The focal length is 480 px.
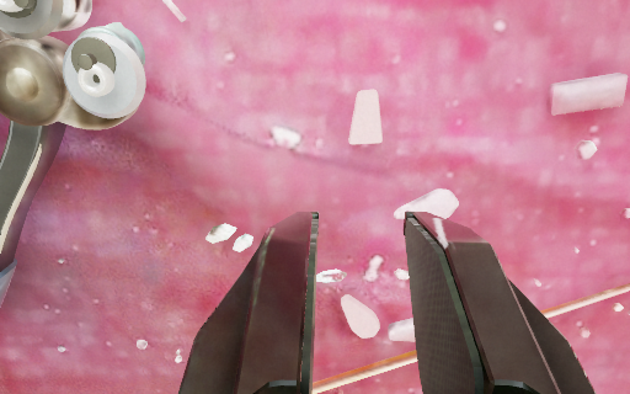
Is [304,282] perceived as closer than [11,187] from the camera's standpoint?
Yes

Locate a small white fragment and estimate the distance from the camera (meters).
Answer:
(338,275), 0.156 meters

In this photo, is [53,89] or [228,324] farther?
[53,89]

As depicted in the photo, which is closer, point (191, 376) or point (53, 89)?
point (191, 376)

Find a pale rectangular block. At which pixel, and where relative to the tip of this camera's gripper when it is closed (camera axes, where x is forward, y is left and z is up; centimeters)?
(572,95), offset (2.5, -5.9, 3.4)

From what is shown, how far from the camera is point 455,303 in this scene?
2.48 inches

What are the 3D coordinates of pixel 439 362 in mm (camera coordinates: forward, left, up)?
(70, -18, -24)

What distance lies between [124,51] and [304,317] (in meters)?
0.09

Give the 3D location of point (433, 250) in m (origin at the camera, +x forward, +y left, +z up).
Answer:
(0.075, -0.019, -0.008)

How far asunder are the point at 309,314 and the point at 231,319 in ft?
0.04

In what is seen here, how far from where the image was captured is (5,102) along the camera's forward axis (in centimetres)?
12.6

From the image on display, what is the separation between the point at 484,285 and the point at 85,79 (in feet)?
0.33

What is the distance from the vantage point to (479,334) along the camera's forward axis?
0.06 meters

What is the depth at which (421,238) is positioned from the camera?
0.279 ft

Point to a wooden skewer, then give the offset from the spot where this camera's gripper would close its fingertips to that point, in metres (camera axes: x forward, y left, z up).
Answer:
(363, 371), offset (0.064, -0.006, -0.055)

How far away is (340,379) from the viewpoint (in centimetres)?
17.1

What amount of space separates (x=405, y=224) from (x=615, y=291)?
0.10 metres

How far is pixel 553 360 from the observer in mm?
62

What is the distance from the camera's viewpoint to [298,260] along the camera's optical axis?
0.07 metres

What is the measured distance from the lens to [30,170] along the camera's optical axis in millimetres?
134
